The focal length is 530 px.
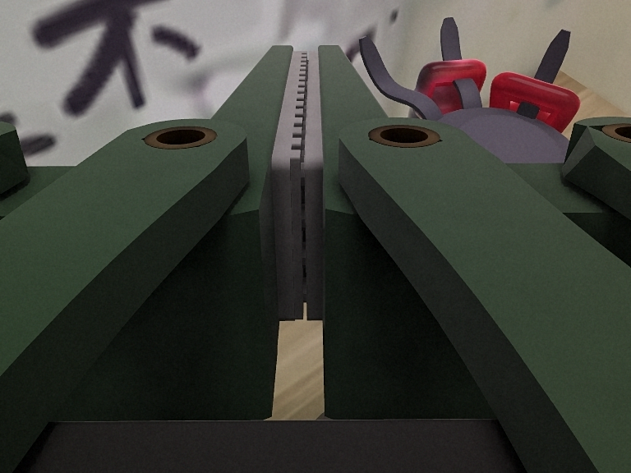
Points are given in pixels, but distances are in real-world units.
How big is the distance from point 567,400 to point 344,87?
0.221 feet

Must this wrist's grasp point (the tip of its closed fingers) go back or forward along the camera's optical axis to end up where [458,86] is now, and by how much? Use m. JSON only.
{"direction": "forward", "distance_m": 0.047}

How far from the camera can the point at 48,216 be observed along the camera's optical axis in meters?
0.031

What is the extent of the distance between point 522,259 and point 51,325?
0.073 ft

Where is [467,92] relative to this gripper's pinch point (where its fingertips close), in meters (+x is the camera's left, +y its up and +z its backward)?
(-0.049, 0.015, -0.046)

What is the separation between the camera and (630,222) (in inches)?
1.66

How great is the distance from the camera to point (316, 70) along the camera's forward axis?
3.75 inches

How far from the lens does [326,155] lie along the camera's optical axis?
5.4cm

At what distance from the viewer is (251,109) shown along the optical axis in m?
0.069

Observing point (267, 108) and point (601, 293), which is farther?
point (267, 108)

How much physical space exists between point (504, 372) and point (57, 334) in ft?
0.063

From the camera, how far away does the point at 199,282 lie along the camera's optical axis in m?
0.045

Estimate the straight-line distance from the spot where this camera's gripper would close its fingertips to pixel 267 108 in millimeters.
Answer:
50

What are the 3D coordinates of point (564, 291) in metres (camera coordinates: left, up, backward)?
(-0.011, -0.003, -0.024)

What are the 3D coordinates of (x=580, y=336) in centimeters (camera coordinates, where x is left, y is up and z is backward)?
(-1.1, -0.4, -2.1)

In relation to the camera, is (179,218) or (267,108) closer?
(179,218)

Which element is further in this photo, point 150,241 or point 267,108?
point 267,108

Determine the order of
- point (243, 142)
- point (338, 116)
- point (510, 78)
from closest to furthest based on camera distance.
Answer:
point (243, 142)
point (338, 116)
point (510, 78)

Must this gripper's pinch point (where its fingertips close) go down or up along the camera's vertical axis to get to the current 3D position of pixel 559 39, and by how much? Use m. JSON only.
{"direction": "up", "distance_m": 0.030}

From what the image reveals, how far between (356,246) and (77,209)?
21mm

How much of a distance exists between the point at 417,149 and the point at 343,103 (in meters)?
0.032

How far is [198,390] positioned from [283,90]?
4.7cm

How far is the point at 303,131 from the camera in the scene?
0.069m

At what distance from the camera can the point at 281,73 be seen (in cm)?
8.8

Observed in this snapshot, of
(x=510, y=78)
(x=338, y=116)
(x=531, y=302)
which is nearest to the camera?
(x=531, y=302)

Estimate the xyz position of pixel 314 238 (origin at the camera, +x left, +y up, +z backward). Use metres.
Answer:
(0.000, 0.000, -0.060)

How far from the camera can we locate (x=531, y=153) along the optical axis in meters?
0.143
